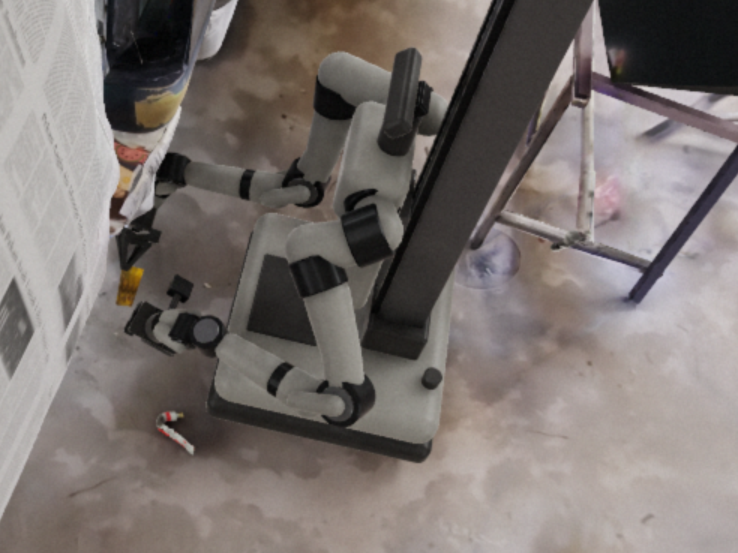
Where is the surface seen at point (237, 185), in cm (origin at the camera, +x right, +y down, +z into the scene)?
(-26.7, -18.6, 203.1)

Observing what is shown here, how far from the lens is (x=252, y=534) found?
2029 millimetres

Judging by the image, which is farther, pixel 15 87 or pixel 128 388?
pixel 128 388

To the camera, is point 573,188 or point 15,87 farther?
point 573,188

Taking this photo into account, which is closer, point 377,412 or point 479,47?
point 479,47

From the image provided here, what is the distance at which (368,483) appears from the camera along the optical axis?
214.6cm

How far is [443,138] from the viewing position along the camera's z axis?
1629 millimetres

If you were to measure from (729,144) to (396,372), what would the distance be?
4.957 feet

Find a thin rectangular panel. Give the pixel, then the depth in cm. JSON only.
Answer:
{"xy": [126, 282], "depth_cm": 212.8}

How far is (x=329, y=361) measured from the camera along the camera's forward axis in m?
1.664

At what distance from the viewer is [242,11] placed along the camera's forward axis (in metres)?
2.860

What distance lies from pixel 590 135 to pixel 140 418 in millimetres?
1400

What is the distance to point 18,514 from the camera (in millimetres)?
1949

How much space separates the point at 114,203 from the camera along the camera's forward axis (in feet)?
5.599

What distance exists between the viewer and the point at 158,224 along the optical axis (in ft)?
7.859

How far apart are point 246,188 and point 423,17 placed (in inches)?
48.65

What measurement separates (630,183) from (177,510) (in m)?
1.574

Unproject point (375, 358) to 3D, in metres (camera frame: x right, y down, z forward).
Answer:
(0.014, 0.174, 2.098)
